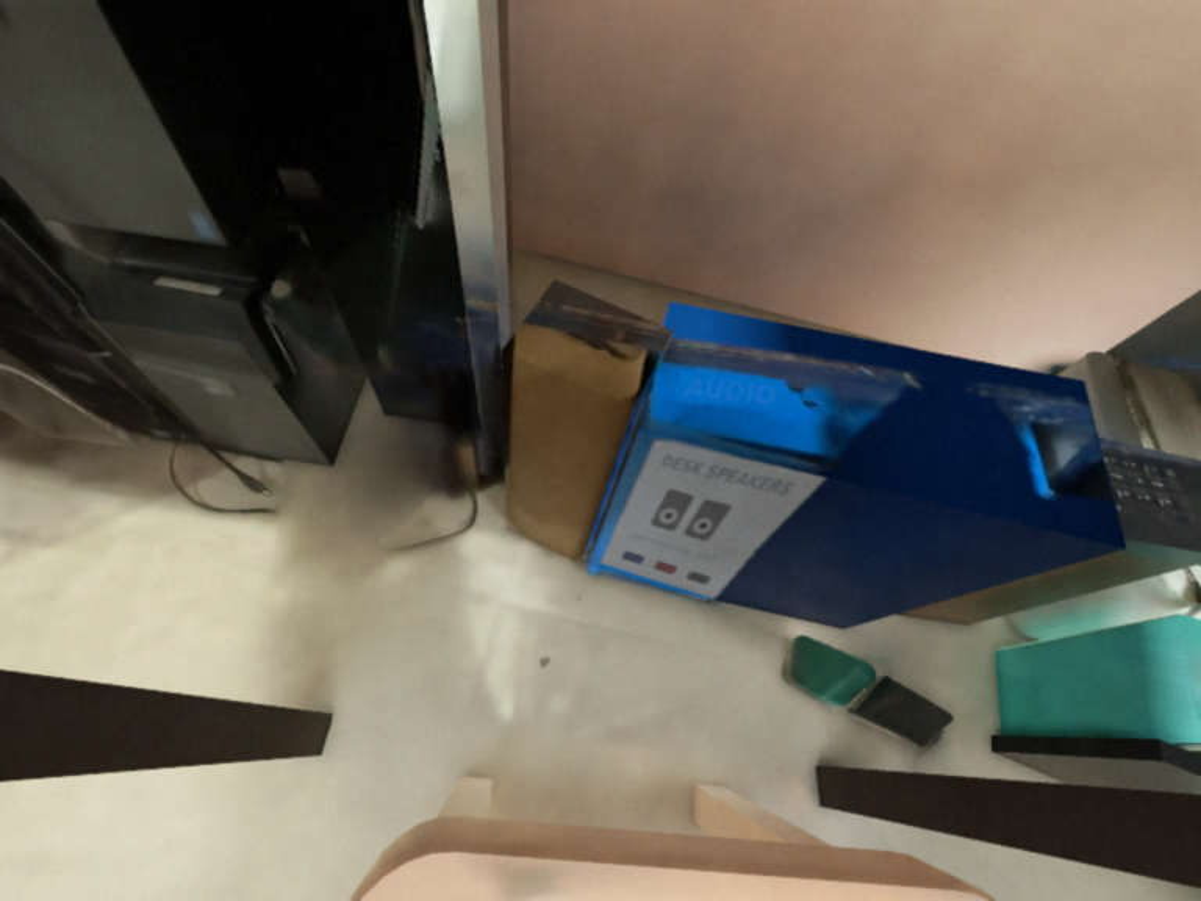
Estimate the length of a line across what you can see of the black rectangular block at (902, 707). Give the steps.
Actual span ~ 6.7 cm
Endpoints: (890, 735), (912, 689)
Span in pixels = sqrt((912 - 890)**2 + (735 - 689)**2) = 51 px
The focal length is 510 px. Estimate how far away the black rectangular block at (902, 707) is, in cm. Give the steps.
Distance = focal length * actual span / span in pixels = 510 * 6.7 / 51 = 67.0 cm
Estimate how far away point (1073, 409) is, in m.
0.450
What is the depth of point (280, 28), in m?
0.348
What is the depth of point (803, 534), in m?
0.529
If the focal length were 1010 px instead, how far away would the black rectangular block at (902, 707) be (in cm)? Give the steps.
Distance = focal length * actual span / span in pixels = 1010 * 6.7 / 51 = 132.7 cm
